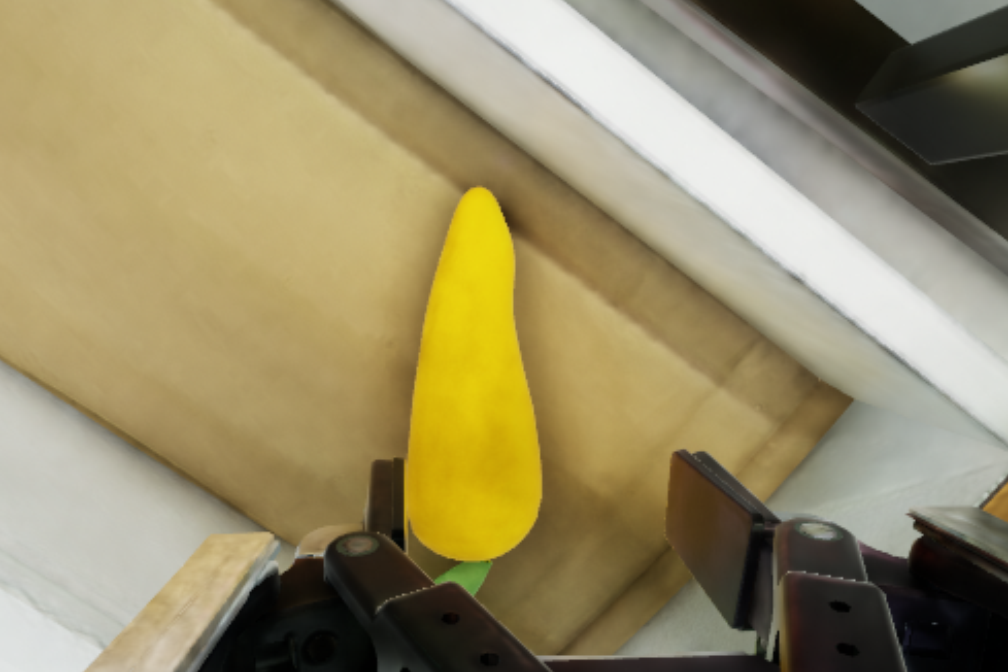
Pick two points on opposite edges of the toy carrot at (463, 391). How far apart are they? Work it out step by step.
Physical span ~ 3.3 cm
Opposite edges: (414, 391), (529, 391)
Apparent span = 529 - 414 = 115 px
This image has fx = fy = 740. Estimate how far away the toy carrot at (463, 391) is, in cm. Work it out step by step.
Distance = focal length * physical span / apparent span = 740 * 3.3 / 115 = 21.2 cm
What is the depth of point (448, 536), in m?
0.21
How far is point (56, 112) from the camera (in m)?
0.21
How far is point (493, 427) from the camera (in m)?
0.20
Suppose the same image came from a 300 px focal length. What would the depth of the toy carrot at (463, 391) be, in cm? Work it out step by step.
Distance = focal length * physical span / apparent span = 300 * 3.3 / 115 = 8.6 cm
